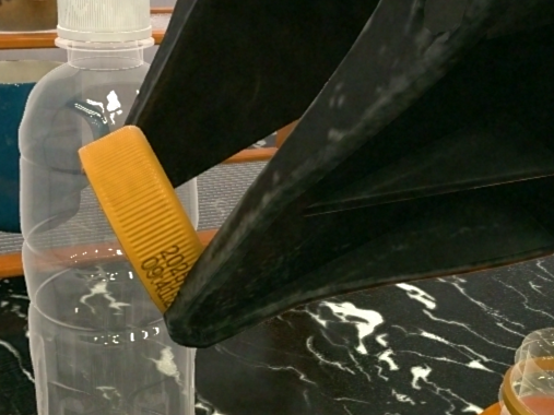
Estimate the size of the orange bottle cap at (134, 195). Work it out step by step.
Physical size ≈ 3.3 cm
Opposite edges: (104, 136), (181, 283)
Apparent size = √((181 - 104)² + (283 - 136)²) = 166 px
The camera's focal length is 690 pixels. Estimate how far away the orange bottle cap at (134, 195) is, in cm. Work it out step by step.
Depth = focal length · physical size / apparent size = 690 · 3.3 / 166 = 13.7 cm
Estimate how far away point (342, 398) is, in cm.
35.7
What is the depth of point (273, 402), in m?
0.353
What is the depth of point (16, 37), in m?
0.432
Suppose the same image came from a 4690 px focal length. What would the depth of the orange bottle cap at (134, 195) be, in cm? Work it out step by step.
Depth = focal length · physical size / apparent size = 4690 · 3.3 / 166 = 93.2 cm
